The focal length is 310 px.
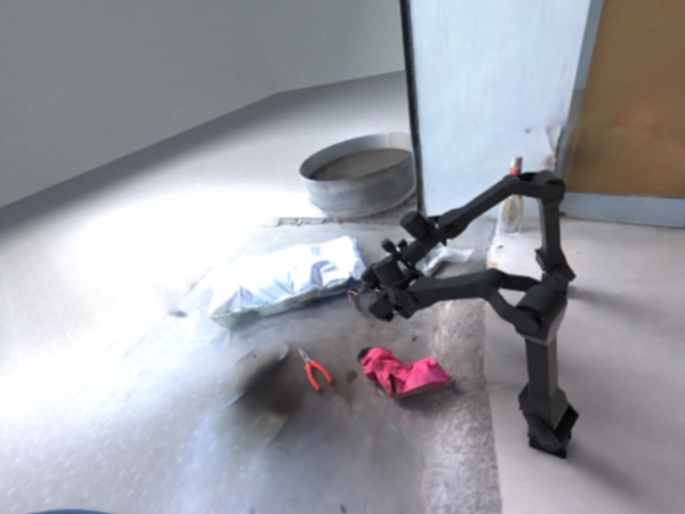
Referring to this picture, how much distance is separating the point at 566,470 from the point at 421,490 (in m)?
0.298

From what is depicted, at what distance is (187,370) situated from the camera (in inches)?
44.27

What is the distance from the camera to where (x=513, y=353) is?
870 millimetres

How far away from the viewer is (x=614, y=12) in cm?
93.9

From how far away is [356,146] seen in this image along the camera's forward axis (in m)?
2.074

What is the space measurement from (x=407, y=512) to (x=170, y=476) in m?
0.651

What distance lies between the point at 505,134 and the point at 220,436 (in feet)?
4.647

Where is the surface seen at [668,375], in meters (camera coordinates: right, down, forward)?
(0.749, 0.276, 0.749)

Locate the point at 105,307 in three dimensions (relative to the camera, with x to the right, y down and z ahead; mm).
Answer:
(-1303, 282, 1619)

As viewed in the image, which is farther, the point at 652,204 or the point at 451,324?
the point at 652,204

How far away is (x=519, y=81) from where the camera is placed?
1099mm

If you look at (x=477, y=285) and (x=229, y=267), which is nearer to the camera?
(x=477, y=285)

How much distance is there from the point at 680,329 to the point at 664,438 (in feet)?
1.078

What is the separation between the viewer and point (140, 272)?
1.864 metres

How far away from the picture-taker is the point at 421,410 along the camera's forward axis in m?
0.841

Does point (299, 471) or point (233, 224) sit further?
point (233, 224)

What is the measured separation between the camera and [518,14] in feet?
3.290
